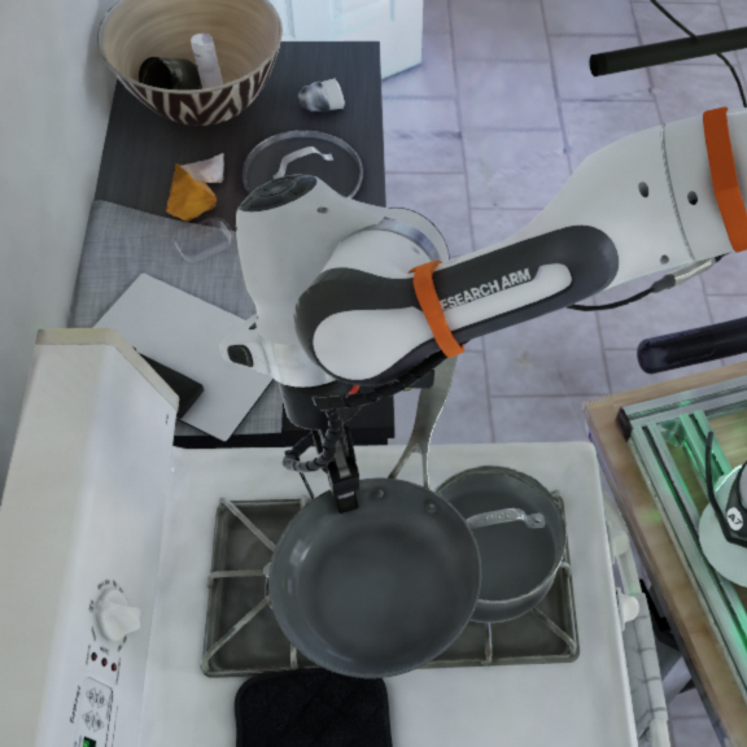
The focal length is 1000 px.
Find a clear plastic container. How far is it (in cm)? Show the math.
Location: (209, 244)
Endpoints: (177, 251), (230, 227)
Size in the image = √((230 − 177)² + (251 − 227)²) = 58 px
True size ≈ 9.7 cm
Distance = focal length × true size ÷ size in the image = 1000 × 9.7 ÷ 58 = 167.2 cm
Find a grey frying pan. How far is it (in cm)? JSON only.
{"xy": [339, 586], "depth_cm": 101.6}
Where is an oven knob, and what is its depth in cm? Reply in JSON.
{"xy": [108, 607], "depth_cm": 94.1}
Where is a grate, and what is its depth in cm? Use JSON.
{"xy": [564, 563], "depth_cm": 122.1}
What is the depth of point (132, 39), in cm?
181.0
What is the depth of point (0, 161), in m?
1.327
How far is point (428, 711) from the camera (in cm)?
114.6
